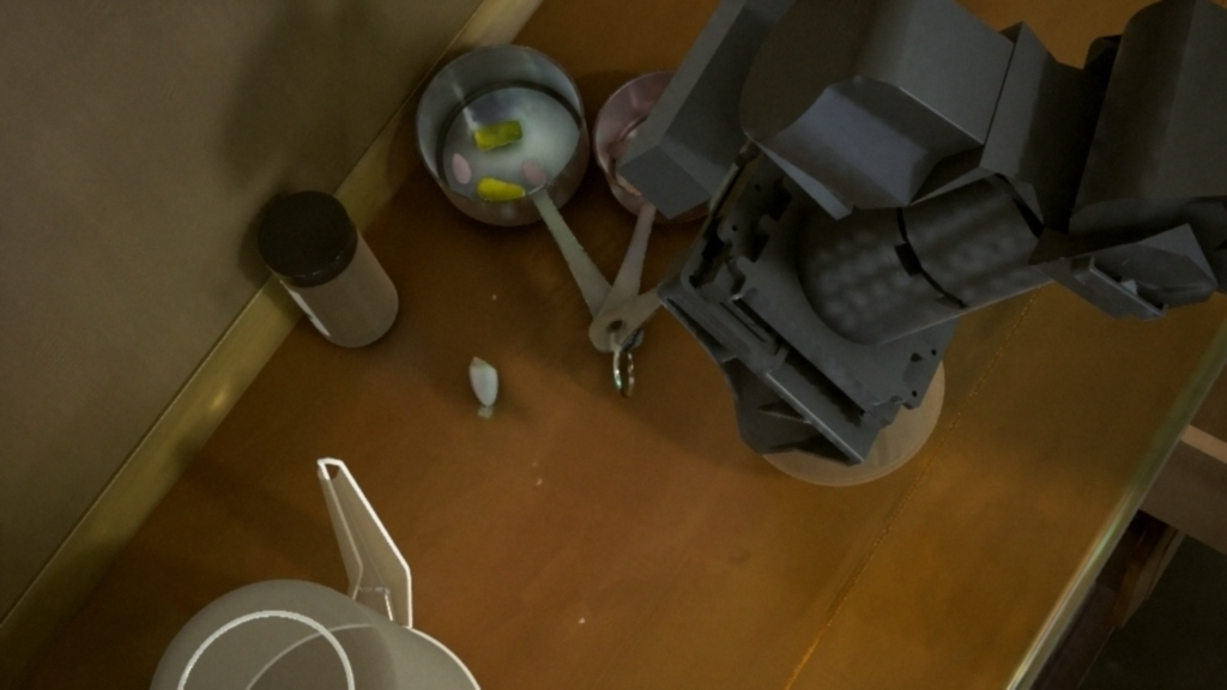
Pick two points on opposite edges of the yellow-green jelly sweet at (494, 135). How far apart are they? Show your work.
True size ~ 2.4 cm
Endpoints: (475, 141), (521, 128)
Apparent size = sqrt((521 - 475)**2 + (141 - 128)**2) = 48 px
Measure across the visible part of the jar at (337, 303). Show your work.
True size ~ 4.2 cm
Endpoints: (311, 321), (384, 273)
Apparent size = sqrt((384 - 311)**2 + (321 - 273)**2) = 87 px
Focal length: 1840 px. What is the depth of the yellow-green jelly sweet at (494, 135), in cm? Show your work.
Depth = focal length * true size / apparent size = 1840 * 2.4 / 48 = 92.0 cm
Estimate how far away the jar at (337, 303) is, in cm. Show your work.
Depth = focal length * true size / apparent size = 1840 * 4.2 / 87 = 88.8 cm
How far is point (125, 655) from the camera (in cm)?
86.4
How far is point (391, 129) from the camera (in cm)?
90.6
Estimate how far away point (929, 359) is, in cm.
66.9
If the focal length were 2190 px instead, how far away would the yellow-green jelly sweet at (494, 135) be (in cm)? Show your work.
Depth = focal length * true size / apparent size = 2190 * 2.4 / 48 = 109.5 cm
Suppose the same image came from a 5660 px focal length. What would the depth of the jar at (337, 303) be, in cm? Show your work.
Depth = focal length * true size / apparent size = 5660 * 4.2 / 87 = 273.2 cm
